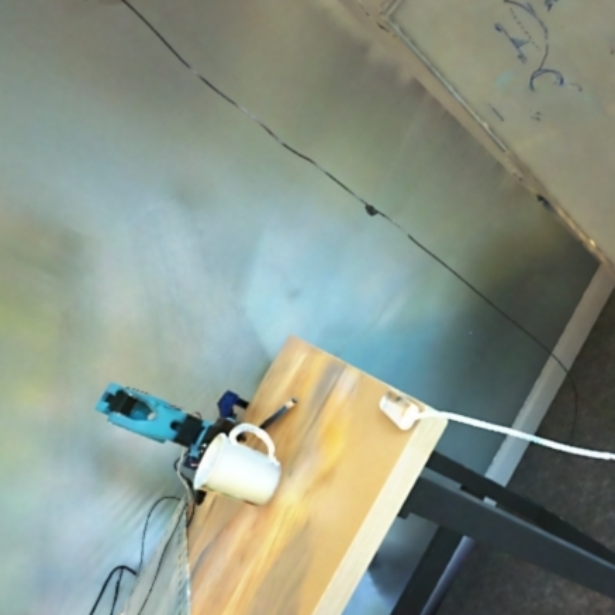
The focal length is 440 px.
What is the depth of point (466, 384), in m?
1.296
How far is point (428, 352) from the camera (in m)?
1.228
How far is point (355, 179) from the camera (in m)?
1.059
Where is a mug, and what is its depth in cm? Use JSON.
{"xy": [239, 472], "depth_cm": 58.7}
